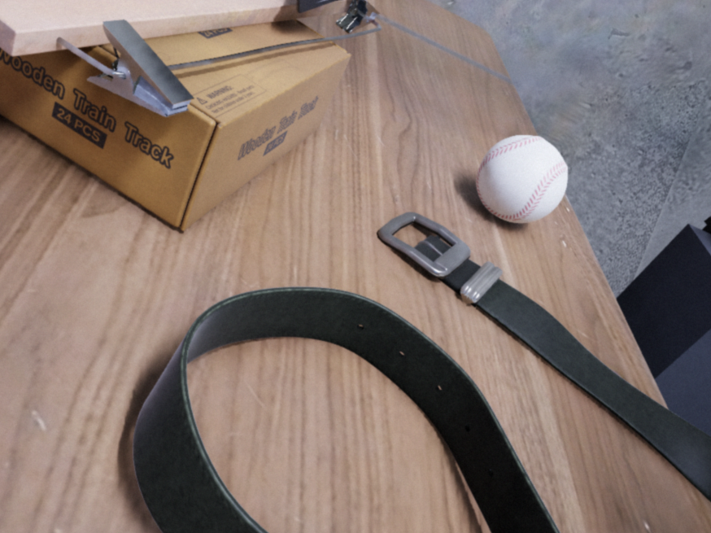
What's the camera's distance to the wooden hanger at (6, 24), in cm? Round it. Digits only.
27
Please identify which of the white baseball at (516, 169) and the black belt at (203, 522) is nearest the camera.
black belt
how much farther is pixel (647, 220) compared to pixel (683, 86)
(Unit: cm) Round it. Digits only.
17
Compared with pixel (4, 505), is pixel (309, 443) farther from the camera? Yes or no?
yes
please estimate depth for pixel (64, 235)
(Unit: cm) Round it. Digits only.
31
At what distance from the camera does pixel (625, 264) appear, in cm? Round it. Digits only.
137
